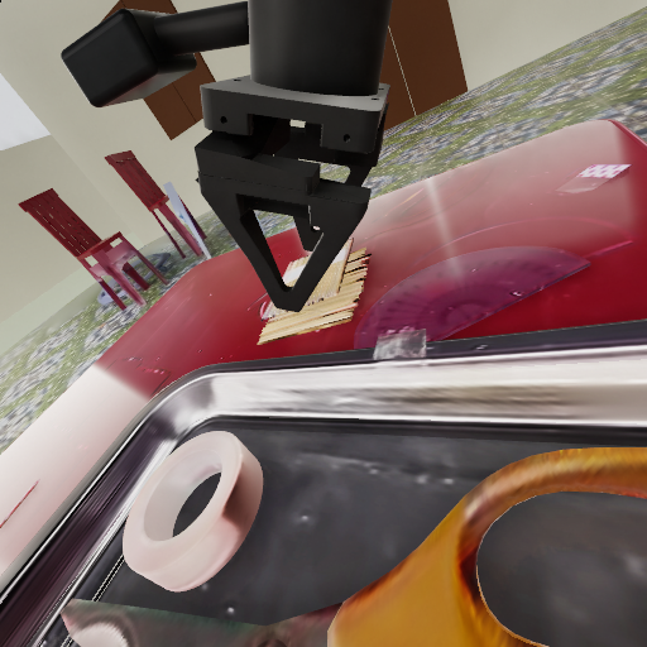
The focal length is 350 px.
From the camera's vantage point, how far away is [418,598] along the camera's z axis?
6.8cm

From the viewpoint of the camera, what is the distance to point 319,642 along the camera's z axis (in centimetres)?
7.6

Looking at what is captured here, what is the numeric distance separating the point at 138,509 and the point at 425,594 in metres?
0.11

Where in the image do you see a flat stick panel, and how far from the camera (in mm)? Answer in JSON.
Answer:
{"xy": [344, 316], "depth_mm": 191}

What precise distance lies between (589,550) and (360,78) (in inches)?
6.43

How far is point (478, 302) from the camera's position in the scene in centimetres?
15.0

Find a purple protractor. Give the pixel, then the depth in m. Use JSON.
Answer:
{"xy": [459, 296], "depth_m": 0.159}

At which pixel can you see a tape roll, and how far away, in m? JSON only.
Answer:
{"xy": [187, 571], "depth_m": 0.105}

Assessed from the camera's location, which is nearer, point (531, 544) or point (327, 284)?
point (531, 544)

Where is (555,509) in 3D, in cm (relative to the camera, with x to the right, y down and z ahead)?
(5.5, 4.4, 8.2)

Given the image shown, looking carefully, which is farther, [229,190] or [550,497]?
[229,190]

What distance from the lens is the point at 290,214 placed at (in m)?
0.15

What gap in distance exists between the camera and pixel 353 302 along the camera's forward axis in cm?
19.3

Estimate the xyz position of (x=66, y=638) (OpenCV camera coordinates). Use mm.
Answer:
(-87, 107, 118)

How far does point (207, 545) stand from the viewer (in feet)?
0.34

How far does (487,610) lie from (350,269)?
18.6cm

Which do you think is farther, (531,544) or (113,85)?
(113,85)

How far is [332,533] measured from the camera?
0.336ft

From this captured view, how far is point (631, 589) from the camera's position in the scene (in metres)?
0.07

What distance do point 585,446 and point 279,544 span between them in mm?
91
